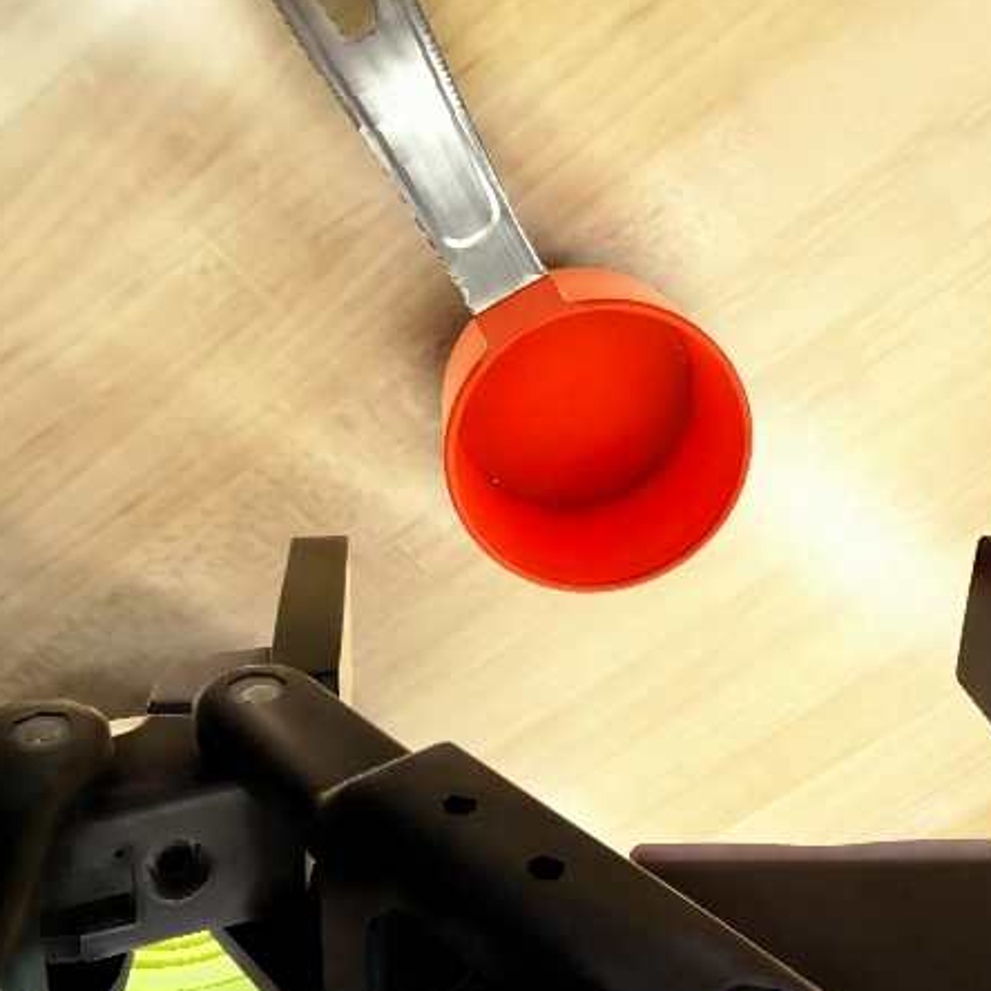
1. In the left-right direction, how far is the surface at (936, 492) from the fingers? No need to be exact.
Right by 9 cm.
2. Distance, please: fingertips to the red measuring cup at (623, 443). No need to be exact.
8 cm.
3. What's the forward offset of the surface at (936, 492) from the fingertips along the tool axis? No need to be exact.
11 cm.
